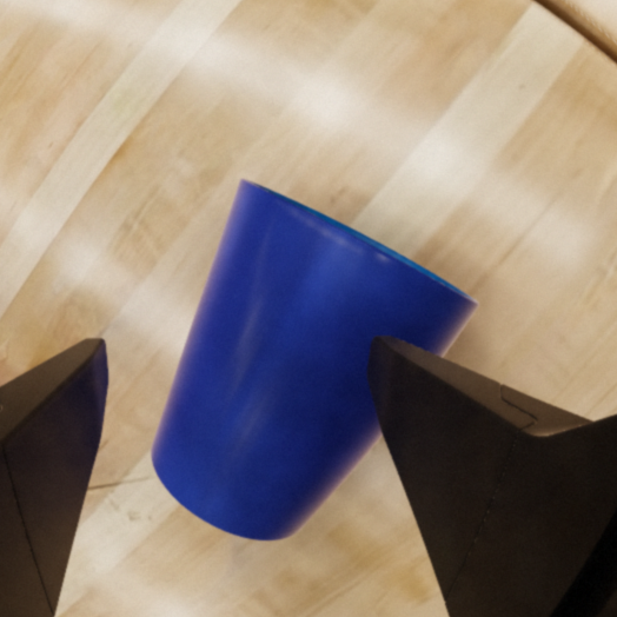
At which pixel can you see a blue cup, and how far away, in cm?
(274, 460), 14.0 cm

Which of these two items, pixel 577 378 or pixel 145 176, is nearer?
pixel 577 378

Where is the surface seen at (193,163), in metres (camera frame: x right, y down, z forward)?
(-0.048, -0.063, 0.216)

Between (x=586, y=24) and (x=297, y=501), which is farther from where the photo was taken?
(x=586, y=24)

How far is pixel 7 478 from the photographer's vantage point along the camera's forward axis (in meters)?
0.06

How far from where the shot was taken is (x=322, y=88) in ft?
0.68

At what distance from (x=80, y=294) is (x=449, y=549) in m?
0.20

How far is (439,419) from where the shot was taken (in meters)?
0.09

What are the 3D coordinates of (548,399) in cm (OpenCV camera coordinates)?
(9.4, 3.3, 18.9)

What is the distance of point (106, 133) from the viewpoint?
0.736 ft

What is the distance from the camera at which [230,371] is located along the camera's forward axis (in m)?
0.14

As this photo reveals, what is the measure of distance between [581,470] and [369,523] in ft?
0.53

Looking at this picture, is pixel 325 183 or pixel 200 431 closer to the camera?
pixel 200 431

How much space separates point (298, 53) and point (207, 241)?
0.299 ft

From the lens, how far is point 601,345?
186 mm

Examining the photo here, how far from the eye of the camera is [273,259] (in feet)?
0.43

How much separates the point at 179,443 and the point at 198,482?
0.043ft

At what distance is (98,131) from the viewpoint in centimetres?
22.5
